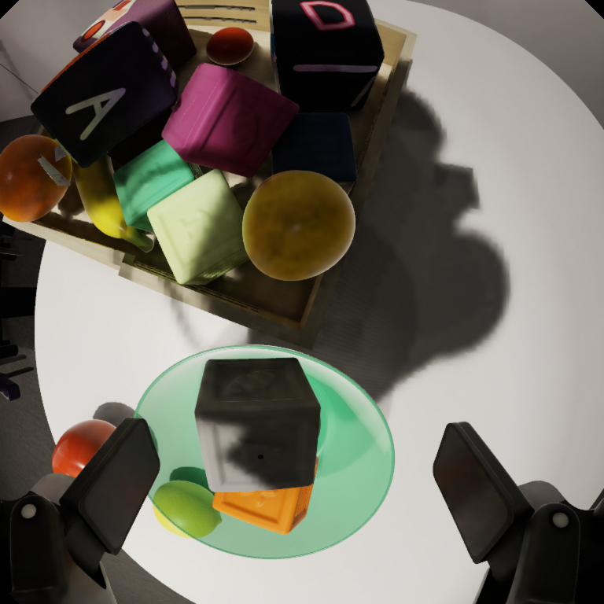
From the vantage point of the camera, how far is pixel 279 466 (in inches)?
4.71

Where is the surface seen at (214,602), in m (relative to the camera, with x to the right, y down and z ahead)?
(-0.121, 0.416, 0.222)

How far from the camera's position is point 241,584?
22.2 cm

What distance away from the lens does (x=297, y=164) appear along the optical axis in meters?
0.155

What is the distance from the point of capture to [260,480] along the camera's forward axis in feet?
0.391

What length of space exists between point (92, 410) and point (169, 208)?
8.29 inches

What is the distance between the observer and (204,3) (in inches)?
6.30

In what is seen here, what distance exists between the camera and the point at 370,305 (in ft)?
0.705

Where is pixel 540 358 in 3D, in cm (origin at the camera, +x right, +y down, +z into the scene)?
(25.3, 6.0, 22.4)

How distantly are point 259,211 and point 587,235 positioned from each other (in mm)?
393

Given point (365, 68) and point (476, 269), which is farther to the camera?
point (476, 269)

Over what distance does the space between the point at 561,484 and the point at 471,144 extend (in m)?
0.484

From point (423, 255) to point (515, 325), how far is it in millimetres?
123

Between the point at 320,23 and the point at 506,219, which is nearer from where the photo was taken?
the point at 320,23

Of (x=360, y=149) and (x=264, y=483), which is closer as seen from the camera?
(x=264, y=483)

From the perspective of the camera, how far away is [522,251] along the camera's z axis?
21.9 cm

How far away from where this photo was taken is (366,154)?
0.160 m
